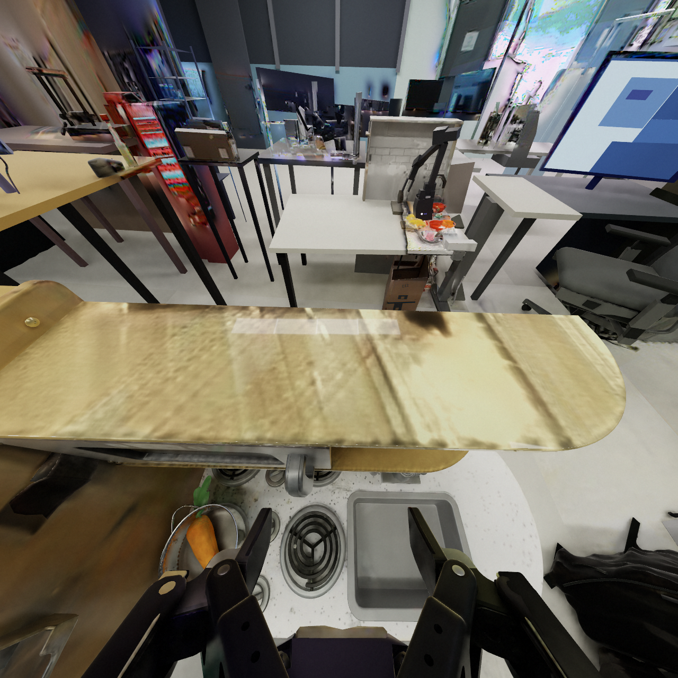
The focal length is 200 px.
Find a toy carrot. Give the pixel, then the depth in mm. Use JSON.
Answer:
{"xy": [207, 550], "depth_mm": 376}

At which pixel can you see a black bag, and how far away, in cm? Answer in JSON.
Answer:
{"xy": [645, 604], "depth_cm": 58.3}

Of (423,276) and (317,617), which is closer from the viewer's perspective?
(317,617)

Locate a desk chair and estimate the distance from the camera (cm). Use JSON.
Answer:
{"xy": [639, 288], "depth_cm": 102.7}

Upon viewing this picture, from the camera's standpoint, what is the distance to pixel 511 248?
1.400 m

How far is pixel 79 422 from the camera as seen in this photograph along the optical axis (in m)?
0.165

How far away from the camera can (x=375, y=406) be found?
0.178m

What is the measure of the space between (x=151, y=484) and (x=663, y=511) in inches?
76.29

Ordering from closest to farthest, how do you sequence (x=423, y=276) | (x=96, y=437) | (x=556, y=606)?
1. (x=96, y=437)
2. (x=556, y=606)
3. (x=423, y=276)

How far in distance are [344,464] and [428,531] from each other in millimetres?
215

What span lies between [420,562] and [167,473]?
48.6cm

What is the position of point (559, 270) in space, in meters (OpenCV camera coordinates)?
(1.258, -0.388, 1.156)

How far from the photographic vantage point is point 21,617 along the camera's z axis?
0.210m

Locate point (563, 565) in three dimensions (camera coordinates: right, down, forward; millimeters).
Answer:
(806, 811, 726)

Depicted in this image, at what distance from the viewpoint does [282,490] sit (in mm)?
476

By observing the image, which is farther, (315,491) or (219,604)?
(315,491)

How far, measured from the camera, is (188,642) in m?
0.074

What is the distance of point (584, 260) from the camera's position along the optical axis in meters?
1.182

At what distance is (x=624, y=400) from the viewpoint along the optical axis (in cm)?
18.5

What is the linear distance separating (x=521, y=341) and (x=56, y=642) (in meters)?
0.593
